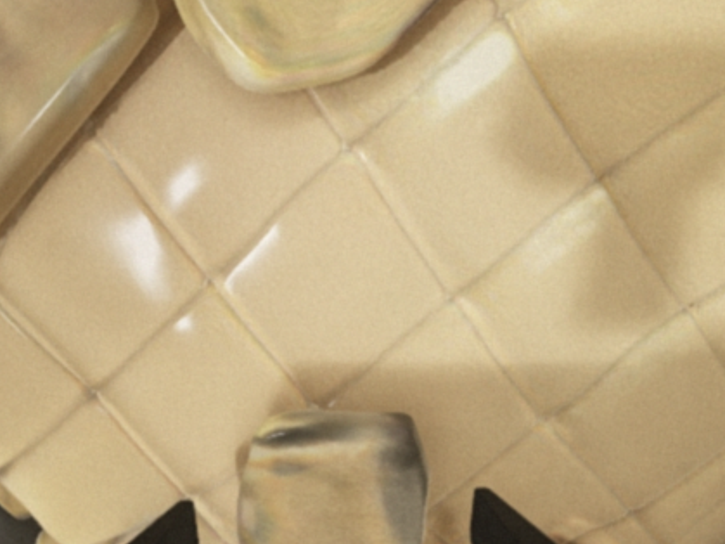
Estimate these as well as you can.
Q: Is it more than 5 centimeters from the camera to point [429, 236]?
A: yes
